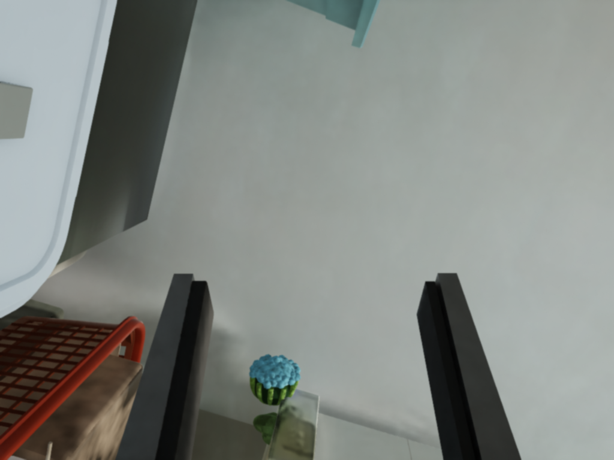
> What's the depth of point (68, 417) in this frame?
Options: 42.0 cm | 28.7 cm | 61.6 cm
28.7 cm
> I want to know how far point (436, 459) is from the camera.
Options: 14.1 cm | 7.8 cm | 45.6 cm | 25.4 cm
45.6 cm
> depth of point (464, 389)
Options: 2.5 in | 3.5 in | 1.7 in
3.5 in
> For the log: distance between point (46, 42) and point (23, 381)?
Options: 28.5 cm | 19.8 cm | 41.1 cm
19.8 cm
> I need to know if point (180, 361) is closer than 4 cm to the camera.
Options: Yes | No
No
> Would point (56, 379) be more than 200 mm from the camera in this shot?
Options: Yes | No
Yes
